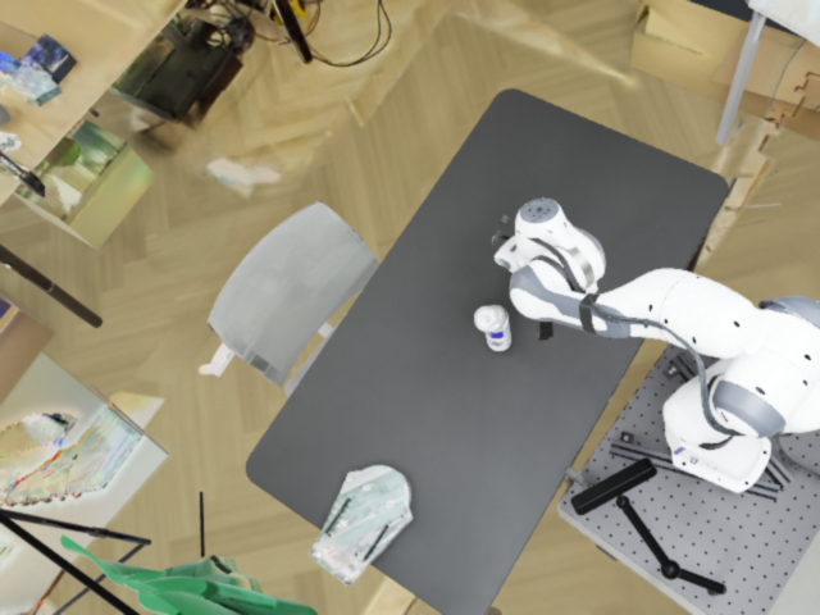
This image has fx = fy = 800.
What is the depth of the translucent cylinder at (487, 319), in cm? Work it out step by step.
True size: about 7.4 cm
Endpoints: (474, 319), (506, 319)
Size in pixels = 506 - 474 = 32 px
Distance = focal length * true size / size in pixels = 800 * 7.4 / 32 = 185.0 cm
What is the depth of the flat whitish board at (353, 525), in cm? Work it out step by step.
True size: about 28.0 cm
Endpoints: (319, 564), (400, 473)
Size in pixels = sqrt((400 - 319)^2 + (564 - 473)^2) = 122 px
Distance = focal length * true size / size in pixels = 800 * 28.0 / 122 = 183.6 cm
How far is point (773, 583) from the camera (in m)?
1.692
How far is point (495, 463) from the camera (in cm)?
189.8
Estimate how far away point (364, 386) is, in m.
2.023
